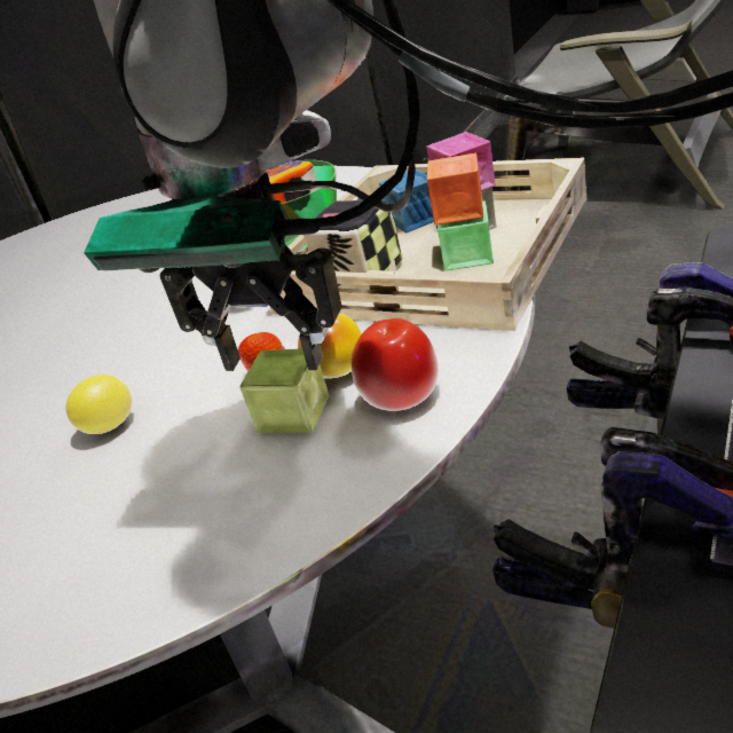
[INFO] range offset the orange block at column 458, row 176 behind the light green block at column 274, row 397 (inches): 5.6
[INFO] greater camera distance (point column 159, row 160, point column 282, row 432): point column 282, row 432
[INFO] estimated depth of the red apple at column 401, row 373 (inches): 24.8
[INFO] the yellow lemon at column 111, row 399 camera distance (inches): 27.9
[INFO] dist the yellow lemon at column 111, row 399 to the orange block at column 458, row 176 (inches): 16.2
[INFO] point column 69, row 12 depth estimate (inches): 60.5
[INFO] true distance the light green block at column 274, row 397 to the red apple at column 401, row 373 (inches): 4.4
